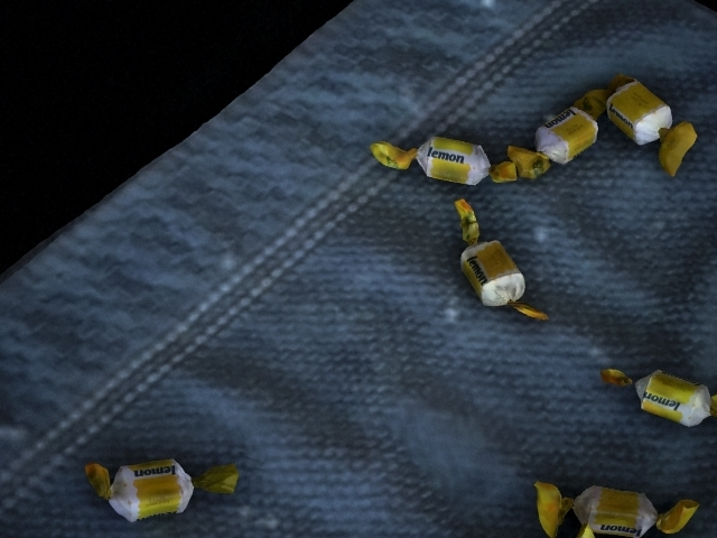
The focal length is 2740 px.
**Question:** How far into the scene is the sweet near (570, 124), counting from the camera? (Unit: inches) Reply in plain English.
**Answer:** The camera is separated from the sweet near (570, 124) by 38.2 in.

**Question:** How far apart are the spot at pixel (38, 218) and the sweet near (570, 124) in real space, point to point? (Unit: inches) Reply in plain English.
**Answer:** The Euclidean distance from the spot at pixel (38, 218) to the sweet near (570, 124) measures 7.5 in.

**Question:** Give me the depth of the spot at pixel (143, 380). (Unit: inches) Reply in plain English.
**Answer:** From the lens, the spot at pixel (143, 380) is about 35.8 in away.

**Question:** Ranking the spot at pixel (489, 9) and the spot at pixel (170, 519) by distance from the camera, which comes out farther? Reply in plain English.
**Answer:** Of the spot at pixel (489, 9) and the spot at pixel (170, 519), the one farther from the camera is the spot at pixel (489, 9).

